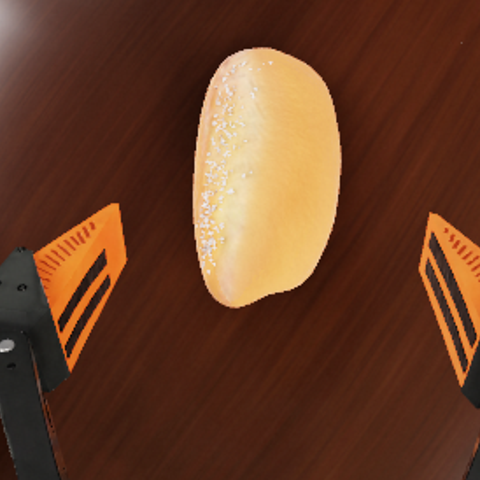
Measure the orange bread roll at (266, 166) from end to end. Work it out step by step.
Actual span ≈ 12.9 cm
Edges: (260, 297), (273, 49)
Span in pixels = sqrt((273 - 260)^2 + (297 - 49)^2) = 248 px
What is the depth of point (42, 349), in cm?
13.6
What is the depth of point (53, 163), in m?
0.313
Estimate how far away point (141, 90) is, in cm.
31.9
